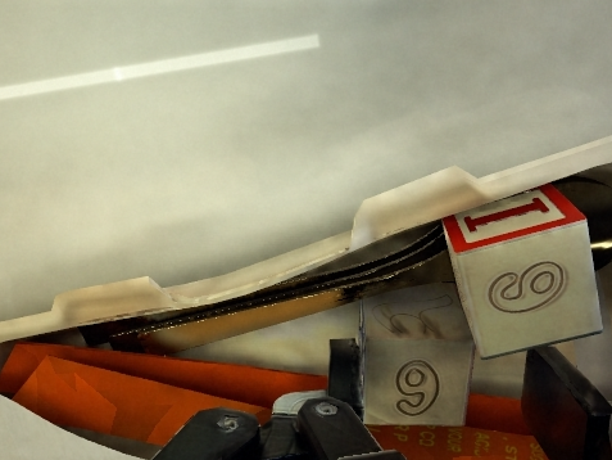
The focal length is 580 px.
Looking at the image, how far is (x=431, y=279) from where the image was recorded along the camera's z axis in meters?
0.168

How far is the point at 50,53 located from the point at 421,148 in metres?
0.107

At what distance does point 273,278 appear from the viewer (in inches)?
5.89

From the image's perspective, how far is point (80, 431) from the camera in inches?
8.47

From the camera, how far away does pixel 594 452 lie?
0.124m

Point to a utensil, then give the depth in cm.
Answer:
(281, 312), 17.8 cm

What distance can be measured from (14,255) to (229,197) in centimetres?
7.3

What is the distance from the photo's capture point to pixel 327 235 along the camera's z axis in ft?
0.593

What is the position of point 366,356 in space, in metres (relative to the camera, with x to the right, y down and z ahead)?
(0.017, 0.035, 0.159)

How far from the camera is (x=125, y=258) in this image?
18.7cm

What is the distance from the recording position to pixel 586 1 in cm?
15.1

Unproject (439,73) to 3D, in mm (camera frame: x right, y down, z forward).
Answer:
(37, -43, 160)

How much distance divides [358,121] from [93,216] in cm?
8.7

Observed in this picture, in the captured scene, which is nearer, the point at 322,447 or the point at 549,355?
the point at 322,447

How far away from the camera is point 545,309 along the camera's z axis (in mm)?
136

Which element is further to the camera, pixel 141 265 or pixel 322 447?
pixel 141 265

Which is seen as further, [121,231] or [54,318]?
[121,231]
